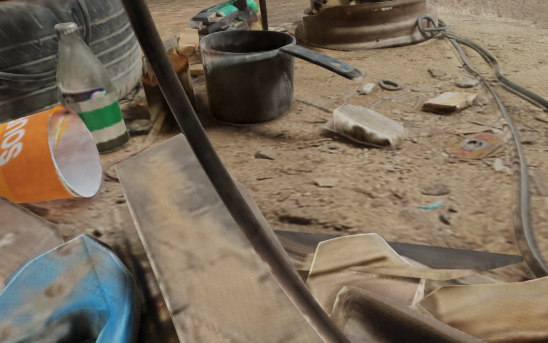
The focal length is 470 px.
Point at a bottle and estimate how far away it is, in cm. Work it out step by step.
Location: (82, 80)
Endpoints: (70, 41), (107, 151)
Span in pixels = √((107 - 70)² + (151 - 41)²) = 116 px
Actual span ≈ 13.4 cm
Depth = focal length × actual span / span in pixels = 470 × 13.4 / 116 = 54.3 cm
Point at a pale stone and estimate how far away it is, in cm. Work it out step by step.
Location: (358, 120)
Endpoints: (333, 114), (404, 138)
Span in pixels = √((404 - 333)² + (138 - 114)²) = 75 px
Actual span ≈ 8.5 cm
Depth = focal length × actual span / span in pixels = 470 × 8.5 / 75 = 53.3 cm
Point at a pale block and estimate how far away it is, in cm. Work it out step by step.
Location: (443, 102)
Endpoints: (423, 102), (467, 103)
Span in pixels = √((467 - 423)² + (103 - 102)²) = 44 px
Actual span ≈ 5.2 cm
Depth = focal length × actual span / span in pixels = 470 × 5.2 / 44 = 55.5 cm
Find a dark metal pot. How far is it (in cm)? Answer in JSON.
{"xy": [243, 87], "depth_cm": 57.2}
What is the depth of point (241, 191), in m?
0.297
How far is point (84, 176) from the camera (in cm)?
49.3
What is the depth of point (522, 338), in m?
0.201
